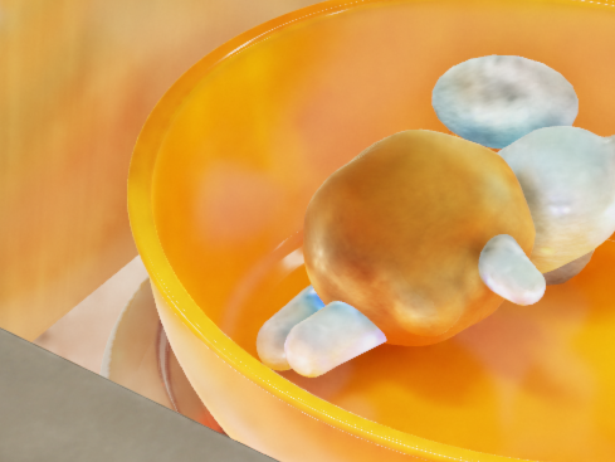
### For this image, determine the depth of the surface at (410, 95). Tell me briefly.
It's 987 mm away.

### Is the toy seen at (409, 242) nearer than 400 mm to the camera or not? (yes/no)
No.

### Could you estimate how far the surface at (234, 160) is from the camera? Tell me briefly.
Roughly 964 mm from the viewpoint.

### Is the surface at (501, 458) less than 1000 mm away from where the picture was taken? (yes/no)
Yes.

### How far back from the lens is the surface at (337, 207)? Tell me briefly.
It's about 929 mm away.

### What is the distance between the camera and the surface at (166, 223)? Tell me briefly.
Roughly 937 mm from the viewpoint.

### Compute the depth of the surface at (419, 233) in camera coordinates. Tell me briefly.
Somewhere near 922 mm.

